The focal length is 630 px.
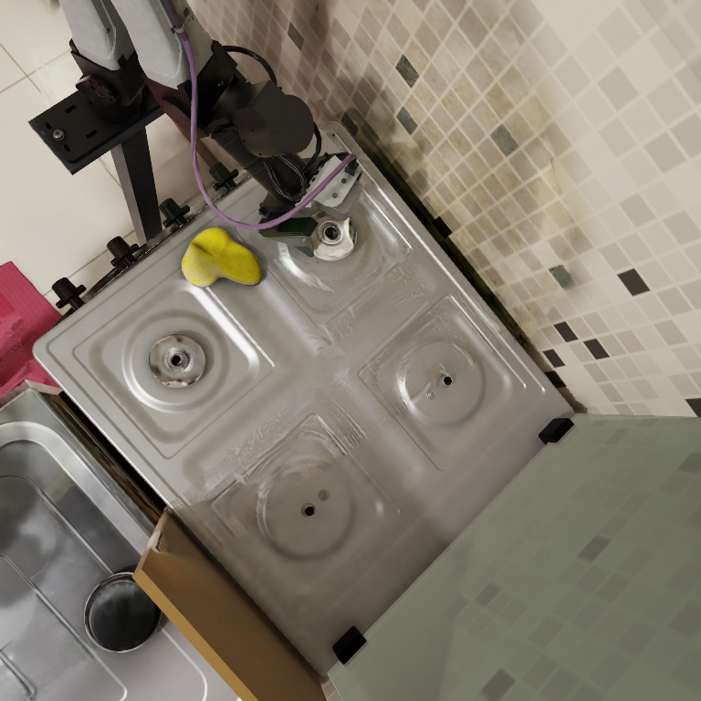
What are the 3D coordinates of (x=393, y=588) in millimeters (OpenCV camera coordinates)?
(57, 315, 839)

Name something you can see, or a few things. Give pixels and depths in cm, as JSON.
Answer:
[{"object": "yellow sponge", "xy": [243, 266], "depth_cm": 82.5}, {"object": "stove knob", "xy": [116, 244], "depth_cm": 83.4}]

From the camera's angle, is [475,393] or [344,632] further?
[475,393]

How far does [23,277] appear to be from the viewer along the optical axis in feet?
5.098

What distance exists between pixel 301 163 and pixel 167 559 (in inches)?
17.90

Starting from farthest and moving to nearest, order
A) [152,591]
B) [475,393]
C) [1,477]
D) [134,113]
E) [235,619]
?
[475,393] > [134,113] > [1,477] > [235,619] > [152,591]

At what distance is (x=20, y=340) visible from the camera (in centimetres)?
153.7

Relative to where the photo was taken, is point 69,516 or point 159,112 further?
point 159,112

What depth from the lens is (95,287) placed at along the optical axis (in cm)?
90.8

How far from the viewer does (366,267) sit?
2.922 ft

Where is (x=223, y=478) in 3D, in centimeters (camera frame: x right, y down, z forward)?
(-16.2, 16.3, 80.7)

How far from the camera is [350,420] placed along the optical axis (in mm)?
857

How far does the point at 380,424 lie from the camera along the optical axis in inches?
34.05

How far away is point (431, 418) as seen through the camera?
0.883m

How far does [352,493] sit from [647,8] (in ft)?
2.043

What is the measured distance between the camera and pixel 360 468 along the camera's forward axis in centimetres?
85.2

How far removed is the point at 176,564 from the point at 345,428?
0.306m

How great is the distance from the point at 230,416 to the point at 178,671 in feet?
1.037
